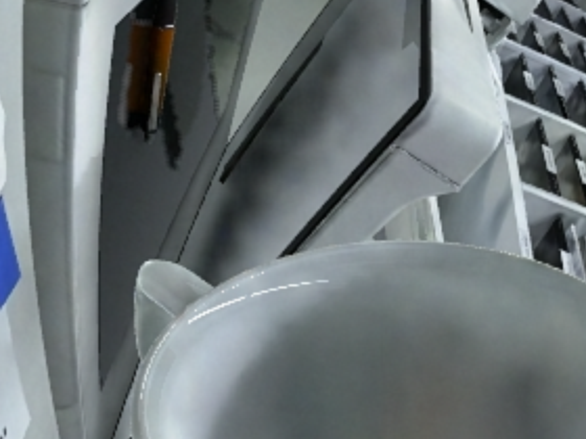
Could you estimate how far point column 461, row 410 is from the camera? Give it in cm. Reply in plain English. Answer: The range from the camera to point column 461, row 410 is 14.6 cm.
The red mug at column 434, row 417 — depth? Give it in cm. Reply in plain English. Answer: The red mug at column 434, row 417 has a depth from the camera of 15.0 cm.
How far are the red mug at column 434, row 417 and the document feeder at column 400, row 97 from each other? Give it in cm. Reply in plain English. Answer: Measured point to point, the red mug at column 434, row 417 and the document feeder at column 400, row 97 are 16.3 cm apart.
Any idea how far point column 74, row 212 is from point column 580, row 82? Give it in cm. Reply in plain English. Answer: The 3D distance between point column 74, row 212 and point column 580, row 82 comes to 110.2 cm.
From where this photo was taken, how far away is the document feeder at column 400, row 97? Give it in cm. Reply in plain English. Answer: From the look of it, the document feeder at column 400, row 97 is 27.5 cm from the camera.
